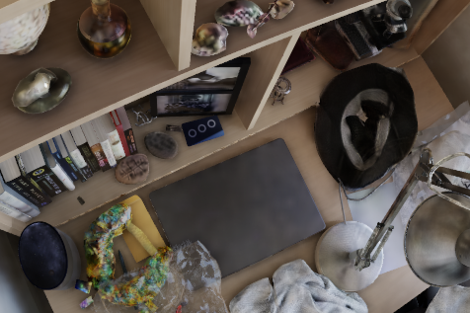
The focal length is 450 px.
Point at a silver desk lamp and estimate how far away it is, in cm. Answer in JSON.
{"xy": [446, 238], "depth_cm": 54.5}
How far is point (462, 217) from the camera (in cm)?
54.6
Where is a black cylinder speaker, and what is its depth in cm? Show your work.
Location: (54, 248)
Edges: (49, 224), (49, 290)
Size in pixels = 290 - 224 = 66 px
Actual size ≈ 13.1 cm
Distance from the camera = focal length · actual size / size in pixels = 450 · 13.1 / 66 = 89.3 cm
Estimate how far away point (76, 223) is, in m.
1.029
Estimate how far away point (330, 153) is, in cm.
110.6
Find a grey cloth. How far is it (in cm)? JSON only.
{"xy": [295, 297], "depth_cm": 93.2}
